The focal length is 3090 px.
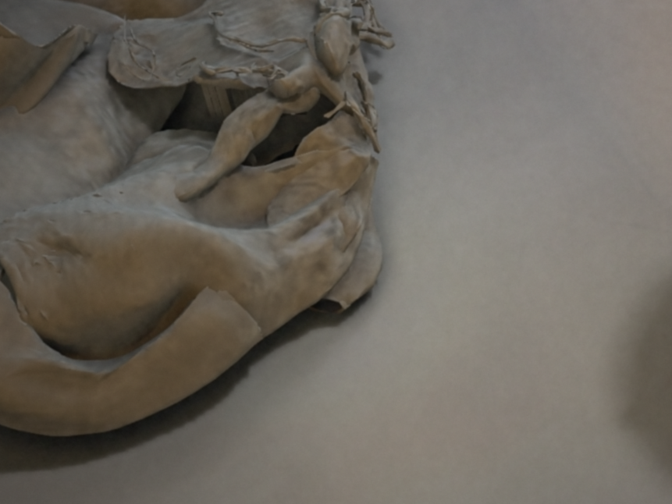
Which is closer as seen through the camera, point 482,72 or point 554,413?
point 554,413

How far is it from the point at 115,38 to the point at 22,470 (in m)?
0.17

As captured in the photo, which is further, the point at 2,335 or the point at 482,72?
the point at 482,72

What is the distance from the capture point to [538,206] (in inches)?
44.03

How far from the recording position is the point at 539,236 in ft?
3.65

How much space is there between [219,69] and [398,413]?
0.14 metres

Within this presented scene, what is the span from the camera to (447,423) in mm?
1071

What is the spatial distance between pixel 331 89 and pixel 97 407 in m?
0.14

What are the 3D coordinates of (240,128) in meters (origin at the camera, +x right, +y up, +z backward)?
(-0.034, 0.044, -1.093)

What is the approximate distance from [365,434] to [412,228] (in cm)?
8.8

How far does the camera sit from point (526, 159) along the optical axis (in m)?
1.13

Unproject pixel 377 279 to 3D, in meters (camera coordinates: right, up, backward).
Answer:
(0.015, -0.010, -1.110)

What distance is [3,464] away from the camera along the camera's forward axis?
108.7 centimetres

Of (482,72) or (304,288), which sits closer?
(304,288)

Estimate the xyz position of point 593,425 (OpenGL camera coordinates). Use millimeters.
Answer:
(89, -60, -1063)

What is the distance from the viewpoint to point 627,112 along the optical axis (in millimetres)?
1137

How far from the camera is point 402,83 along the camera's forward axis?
1.16 meters

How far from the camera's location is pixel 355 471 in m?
1.07

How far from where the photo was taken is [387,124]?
1.15 m

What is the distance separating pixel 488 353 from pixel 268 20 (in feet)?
0.49

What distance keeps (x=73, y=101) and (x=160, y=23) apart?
0.05 meters
